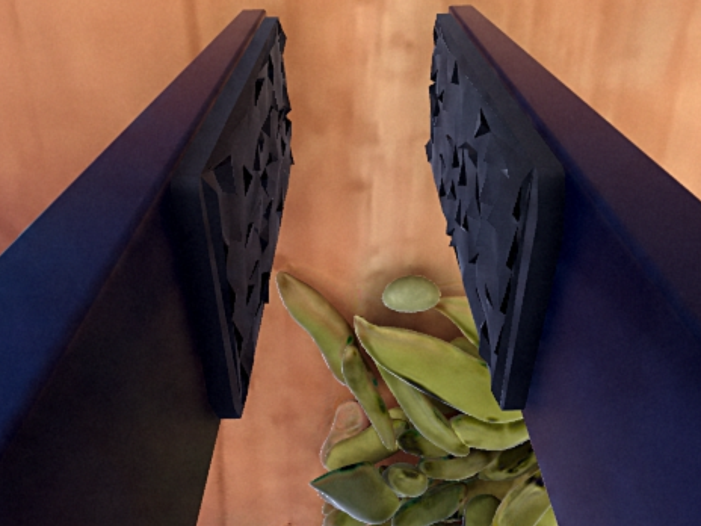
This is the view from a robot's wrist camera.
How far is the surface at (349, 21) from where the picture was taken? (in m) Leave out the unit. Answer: 0.104
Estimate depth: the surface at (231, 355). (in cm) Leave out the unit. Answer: 5.0
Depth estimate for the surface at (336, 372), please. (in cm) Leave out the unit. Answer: 14.9
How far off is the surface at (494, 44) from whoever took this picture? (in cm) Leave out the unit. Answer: 6.0
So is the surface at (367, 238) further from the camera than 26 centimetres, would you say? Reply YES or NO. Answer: NO
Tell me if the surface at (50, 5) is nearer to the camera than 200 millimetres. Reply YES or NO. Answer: YES
